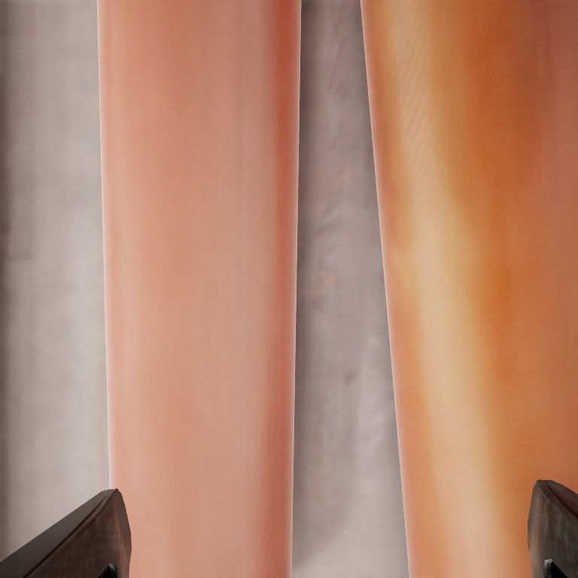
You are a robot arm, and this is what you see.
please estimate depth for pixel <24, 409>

19.9 centimeters

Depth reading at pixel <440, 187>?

12.0 centimeters

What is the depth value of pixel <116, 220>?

13.2 centimeters

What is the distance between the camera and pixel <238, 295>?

13.0 centimeters

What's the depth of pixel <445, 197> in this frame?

12.0 centimeters

